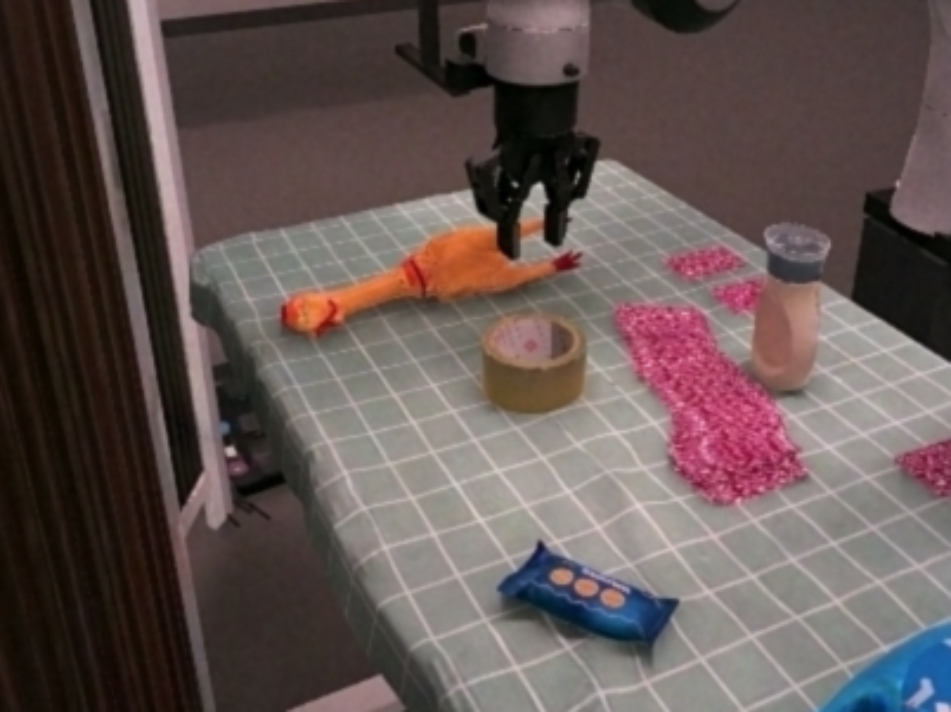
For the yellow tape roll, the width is 0.094 metres.
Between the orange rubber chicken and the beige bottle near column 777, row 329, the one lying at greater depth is the orange rubber chicken.
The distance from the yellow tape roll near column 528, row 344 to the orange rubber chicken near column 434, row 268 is 0.153 metres.
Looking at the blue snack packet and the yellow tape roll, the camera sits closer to the blue snack packet.
